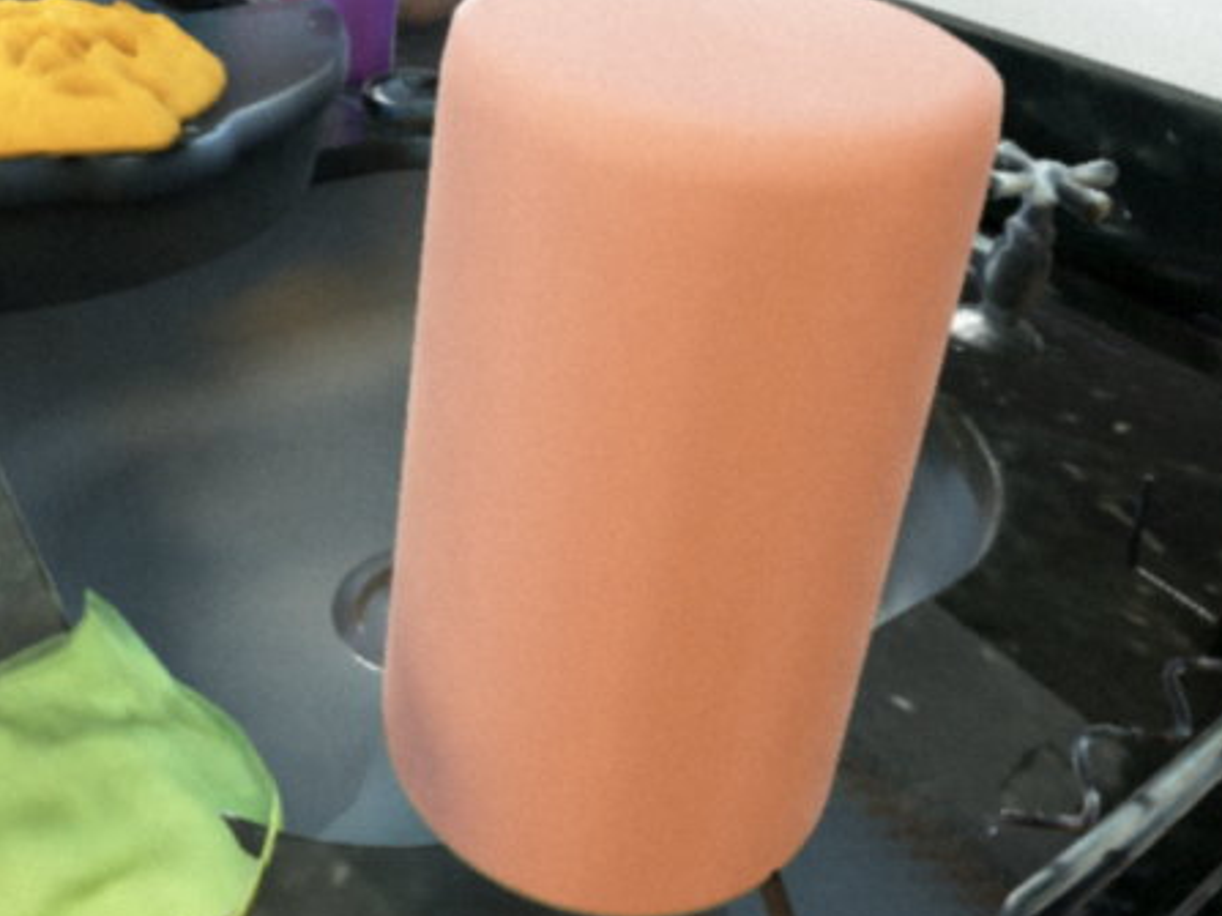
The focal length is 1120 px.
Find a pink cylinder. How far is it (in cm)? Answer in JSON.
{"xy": [611, 299], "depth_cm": 11.6}
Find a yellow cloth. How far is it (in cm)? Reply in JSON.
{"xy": [53, 108], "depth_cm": 40.3}
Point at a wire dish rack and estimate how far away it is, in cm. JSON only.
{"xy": [1187, 786], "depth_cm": 24.6}
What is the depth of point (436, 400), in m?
0.14
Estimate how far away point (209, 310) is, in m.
0.61
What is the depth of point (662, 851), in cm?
15.4
